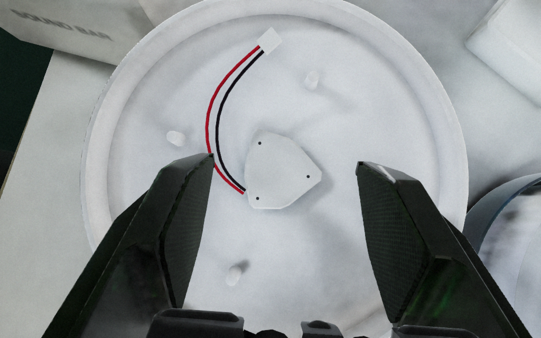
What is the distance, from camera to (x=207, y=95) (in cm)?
14.6

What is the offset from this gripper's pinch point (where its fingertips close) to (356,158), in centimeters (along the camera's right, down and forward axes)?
(3.6, -0.4, 3.4)

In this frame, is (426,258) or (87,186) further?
(87,186)

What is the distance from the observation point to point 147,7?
0.463ft

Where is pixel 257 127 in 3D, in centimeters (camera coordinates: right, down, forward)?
(-0.7, -2.0, 14.6)

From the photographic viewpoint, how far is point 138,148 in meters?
0.146

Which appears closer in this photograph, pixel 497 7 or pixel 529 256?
pixel 529 256

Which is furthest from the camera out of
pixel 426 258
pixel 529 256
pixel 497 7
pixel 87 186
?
pixel 497 7

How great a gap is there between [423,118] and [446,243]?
10.1 cm

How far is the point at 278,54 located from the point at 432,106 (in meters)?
0.076

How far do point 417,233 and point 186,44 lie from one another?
0.134 meters

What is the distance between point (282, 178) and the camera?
138 mm

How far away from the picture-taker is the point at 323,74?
0.481 feet

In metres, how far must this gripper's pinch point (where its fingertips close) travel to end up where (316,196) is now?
0.040

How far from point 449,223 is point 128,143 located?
0.449ft

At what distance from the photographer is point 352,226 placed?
144mm

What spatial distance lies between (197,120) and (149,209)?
88 mm

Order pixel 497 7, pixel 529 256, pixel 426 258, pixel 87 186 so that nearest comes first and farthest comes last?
1. pixel 426 258
2. pixel 87 186
3. pixel 529 256
4. pixel 497 7

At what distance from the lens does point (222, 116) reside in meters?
0.146

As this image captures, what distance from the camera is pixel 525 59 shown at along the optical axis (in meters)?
0.213

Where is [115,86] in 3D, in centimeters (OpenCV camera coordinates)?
(-6.9, -3.7, 13.2)

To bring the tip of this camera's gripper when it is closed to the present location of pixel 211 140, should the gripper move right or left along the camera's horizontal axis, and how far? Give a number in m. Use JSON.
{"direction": "left", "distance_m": 0.035}

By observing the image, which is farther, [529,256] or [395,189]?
[529,256]

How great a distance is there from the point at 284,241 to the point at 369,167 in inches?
2.46

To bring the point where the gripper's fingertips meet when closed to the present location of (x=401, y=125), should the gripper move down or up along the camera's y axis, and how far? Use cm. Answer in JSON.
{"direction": "up", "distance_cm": 2.0}

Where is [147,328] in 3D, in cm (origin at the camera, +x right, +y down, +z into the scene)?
(-2.9, 3.7, 6.9)

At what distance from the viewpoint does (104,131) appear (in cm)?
13.8
